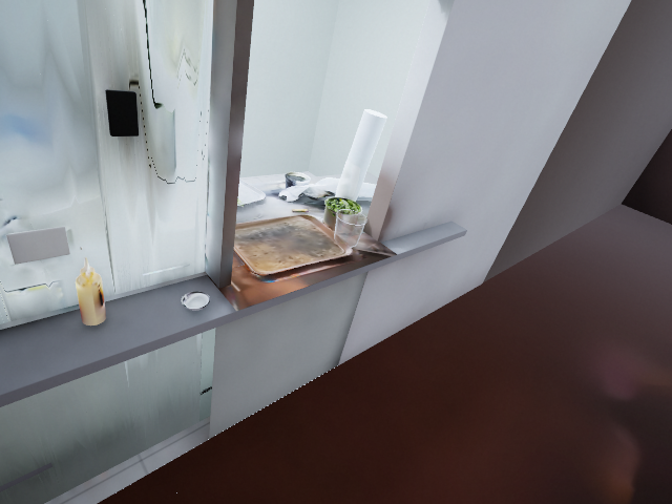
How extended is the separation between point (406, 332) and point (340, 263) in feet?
4.039

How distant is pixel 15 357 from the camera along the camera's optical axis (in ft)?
2.777

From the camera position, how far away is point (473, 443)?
73.78 inches

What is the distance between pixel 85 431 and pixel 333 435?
101.0 cm

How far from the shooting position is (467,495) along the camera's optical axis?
1647mm

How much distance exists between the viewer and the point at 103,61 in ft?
2.506

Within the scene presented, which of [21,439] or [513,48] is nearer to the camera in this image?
[21,439]

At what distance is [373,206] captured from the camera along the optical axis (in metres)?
1.652

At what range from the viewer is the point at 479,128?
69.10 inches

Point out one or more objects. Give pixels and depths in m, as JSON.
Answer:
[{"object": "clear container", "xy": [341, 229], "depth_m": 1.532}, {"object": "crumpled white bags", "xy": [323, 189], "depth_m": 1.814}, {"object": "small white round dish", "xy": [193, 301], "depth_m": 1.097}, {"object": "brown dirty tray", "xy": [310, 240], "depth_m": 1.546}]

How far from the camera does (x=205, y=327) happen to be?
3.509 feet

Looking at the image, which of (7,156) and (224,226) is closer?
(7,156)

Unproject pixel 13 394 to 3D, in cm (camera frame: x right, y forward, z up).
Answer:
(-69.1, 78.8, -30.4)

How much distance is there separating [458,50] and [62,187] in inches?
52.14

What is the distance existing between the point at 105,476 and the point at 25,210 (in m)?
1.142

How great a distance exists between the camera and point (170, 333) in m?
1.000

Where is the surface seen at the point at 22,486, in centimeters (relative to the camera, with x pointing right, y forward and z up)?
(-102.1, 119.9, -76.4)

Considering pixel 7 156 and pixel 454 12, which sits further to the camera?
pixel 454 12
